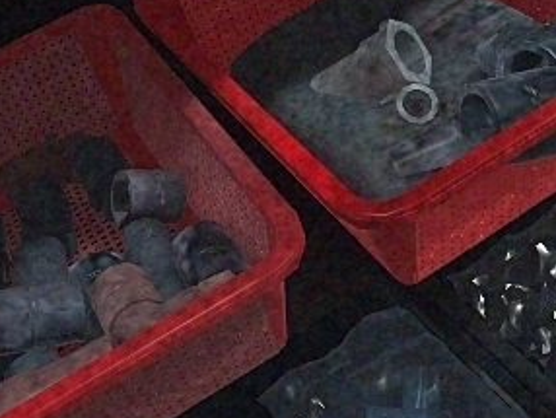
How far into the scene is the pipe connector at (105, 152), counting from the camera in mm?
687 mm
How far into the scene is the point at (434, 86), counting from the camera in mm?
639 mm
How far into the scene is the point at (498, 24), counting from the camera in mm?
659 mm
How far into the scene is the point at (496, 179), counting from the camera in mm?
532 mm
